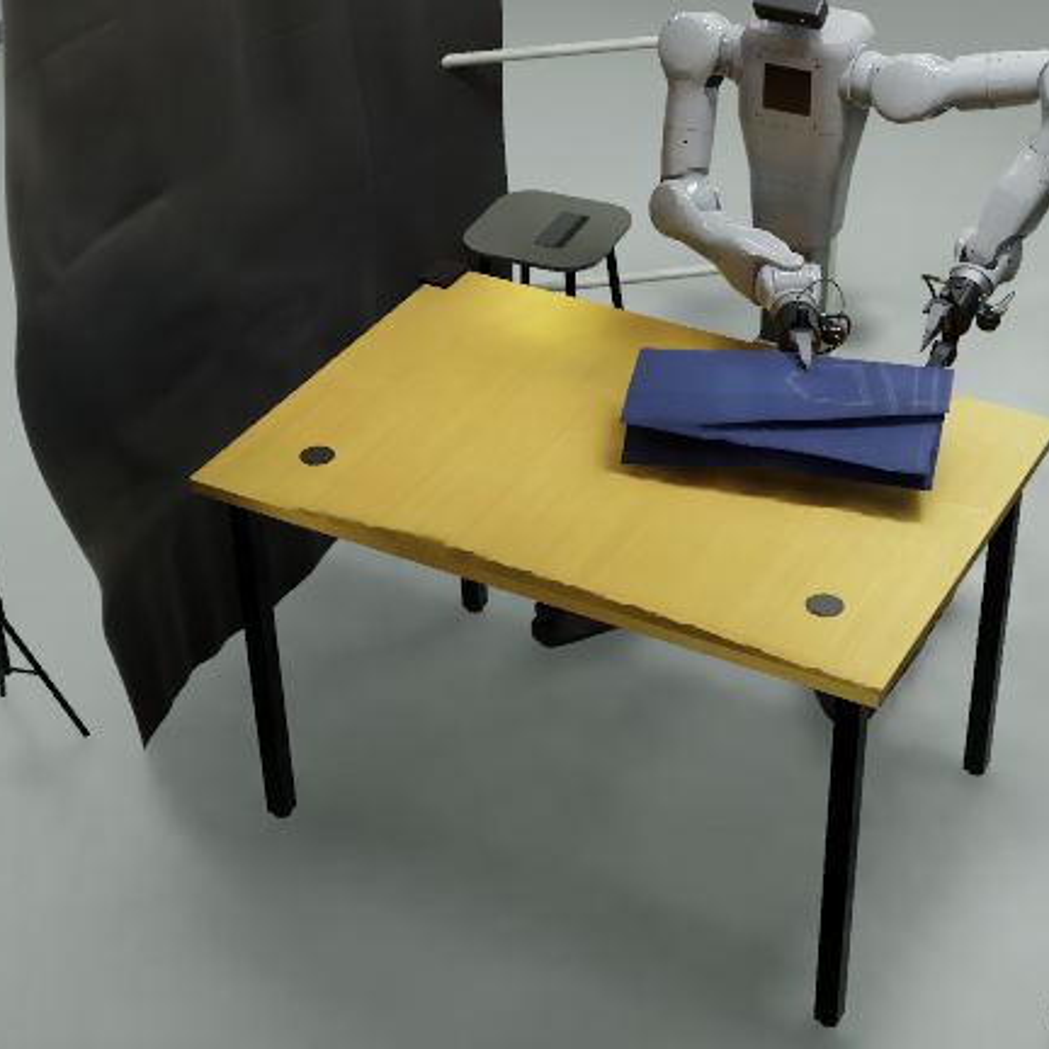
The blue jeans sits 3.50 m from the camera.
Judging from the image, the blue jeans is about 0.51 m long.
